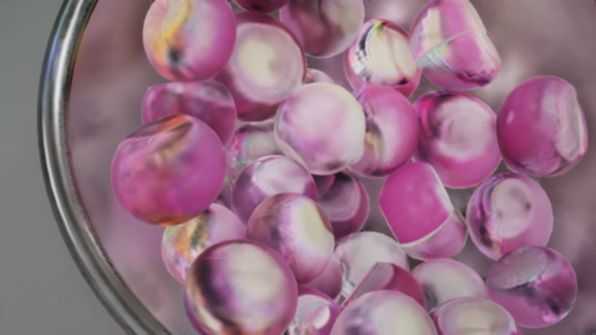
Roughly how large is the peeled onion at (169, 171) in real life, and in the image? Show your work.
Real size: about 5.6 cm
Edge pixels: (115, 198), (222, 145)
Size in the image = sqrt((222 - 115)^2 + (198 - 145)^2) = 119 px
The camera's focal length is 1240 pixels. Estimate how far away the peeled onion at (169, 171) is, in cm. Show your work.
Depth = focal length * real size / size in the image = 1240 * 5.6 / 119 = 58.4 cm
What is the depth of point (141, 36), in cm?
65.9
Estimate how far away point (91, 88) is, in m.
0.619
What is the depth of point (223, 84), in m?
0.643
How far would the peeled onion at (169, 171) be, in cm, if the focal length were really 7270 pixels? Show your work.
Depth = focal length * real size / size in the image = 7270 * 5.6 / 119 = 342.1 cm
